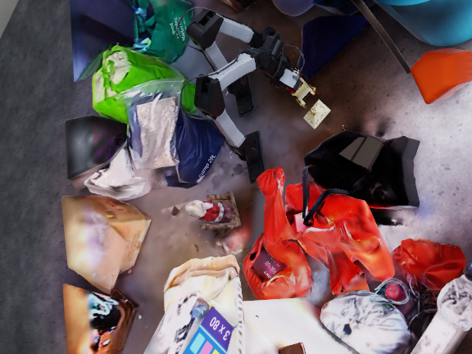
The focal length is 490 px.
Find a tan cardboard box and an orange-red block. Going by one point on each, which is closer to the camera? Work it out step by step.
Tan cardboard box: at (107, 225), depth ≈ 227.4 cm
Orange-red block: at (442, 65), depth ≈ 159.1 cm
Comparison: 159.1 < 227.4
Answer: orange-red block
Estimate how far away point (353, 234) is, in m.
1.429
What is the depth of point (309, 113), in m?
1.979
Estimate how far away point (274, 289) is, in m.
1.701
